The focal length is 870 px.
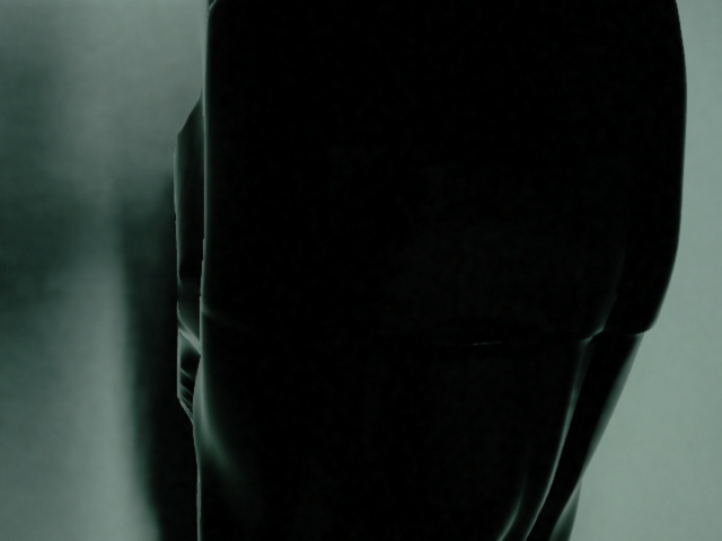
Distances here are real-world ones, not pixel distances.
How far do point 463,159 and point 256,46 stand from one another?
1.8cm

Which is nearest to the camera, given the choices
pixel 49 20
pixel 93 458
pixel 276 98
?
pixel 276 98

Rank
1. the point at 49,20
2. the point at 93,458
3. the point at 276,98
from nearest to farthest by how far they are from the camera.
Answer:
the point at 276,98
the point at 93,458
the point at 49,20

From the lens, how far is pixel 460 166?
0.210 ft

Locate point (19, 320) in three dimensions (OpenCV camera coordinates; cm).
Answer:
(-5.4, 0.8, 13.6)

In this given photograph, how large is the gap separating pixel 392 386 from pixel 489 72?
2.6 centimetres

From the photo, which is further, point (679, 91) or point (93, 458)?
point (93, 458)

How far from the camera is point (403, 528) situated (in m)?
0.073

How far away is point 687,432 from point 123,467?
0.090 metres

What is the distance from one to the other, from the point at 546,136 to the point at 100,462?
8.7cm

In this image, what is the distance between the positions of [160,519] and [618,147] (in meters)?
0.085

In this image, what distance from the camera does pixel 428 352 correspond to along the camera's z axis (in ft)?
0.223

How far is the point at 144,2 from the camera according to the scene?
0.596 ft

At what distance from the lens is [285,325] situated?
0.224ft

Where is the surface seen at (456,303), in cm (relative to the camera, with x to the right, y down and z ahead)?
(0.7, 0.3, 6.6)

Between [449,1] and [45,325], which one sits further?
[45,325]

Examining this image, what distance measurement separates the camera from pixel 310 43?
0.065 m

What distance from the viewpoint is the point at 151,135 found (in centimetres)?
16.2

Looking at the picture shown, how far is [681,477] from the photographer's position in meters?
0.139

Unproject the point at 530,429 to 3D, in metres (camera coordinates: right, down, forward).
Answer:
(0.014, 0.013, 0.072)

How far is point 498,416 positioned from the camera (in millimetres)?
70

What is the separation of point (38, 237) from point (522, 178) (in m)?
0.104

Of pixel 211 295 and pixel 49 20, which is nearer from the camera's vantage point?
pixel 211 295
